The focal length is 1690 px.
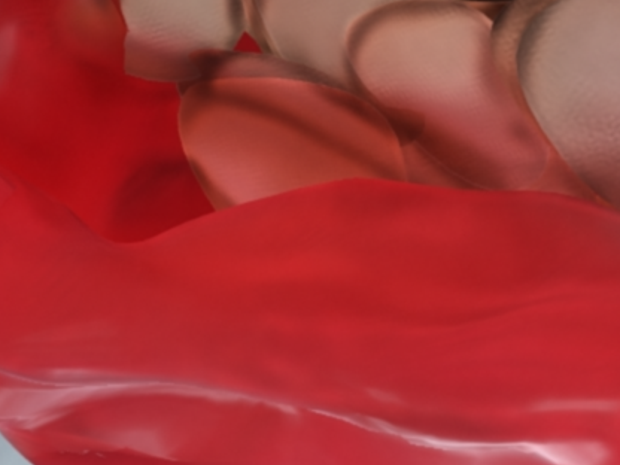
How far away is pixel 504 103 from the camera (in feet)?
0.994

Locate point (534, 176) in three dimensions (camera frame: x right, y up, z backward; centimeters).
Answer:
(4.2, 1.0, -31.5)

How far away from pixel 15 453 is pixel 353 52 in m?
0.248

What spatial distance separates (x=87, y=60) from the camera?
33.3cm

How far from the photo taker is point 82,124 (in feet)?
1.115

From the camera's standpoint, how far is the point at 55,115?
33.4 cm

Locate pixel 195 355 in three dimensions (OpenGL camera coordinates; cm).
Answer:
(-1.9, -2.0, -28.2)

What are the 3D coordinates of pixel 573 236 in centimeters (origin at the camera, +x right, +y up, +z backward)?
(4.4, -0.1, -28.0)

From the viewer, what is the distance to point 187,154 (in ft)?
1.182

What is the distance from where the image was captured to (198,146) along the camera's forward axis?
0.354 meters

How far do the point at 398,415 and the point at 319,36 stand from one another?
8.0 centimetres

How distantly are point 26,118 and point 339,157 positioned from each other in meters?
0.062

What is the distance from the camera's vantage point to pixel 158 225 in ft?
1.280

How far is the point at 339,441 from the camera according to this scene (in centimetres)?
33.2

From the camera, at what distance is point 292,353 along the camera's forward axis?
26.9 centimetres
